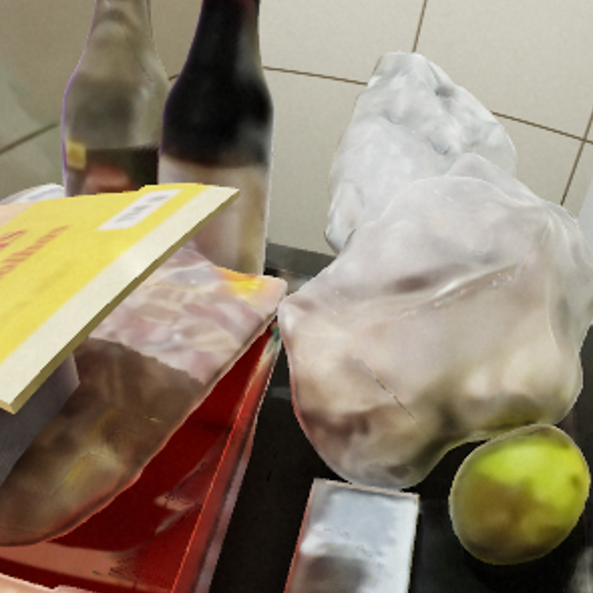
Is the green fruit at 495,483 at a shallower depth than the point at 93,294? Return JSON.
=> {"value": false}
What is the depth value of the point at 195,55 in centimetres? Return JSON.
=> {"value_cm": 19.5}
Compute the depth of the point at 473,183 in camera coordinates. I need it in centimetres. Return JSON.
=> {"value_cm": 15.8}
How far from the camera would you say the point at 189,193 is in centimetres? Return JSON.
=> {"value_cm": 11.7}
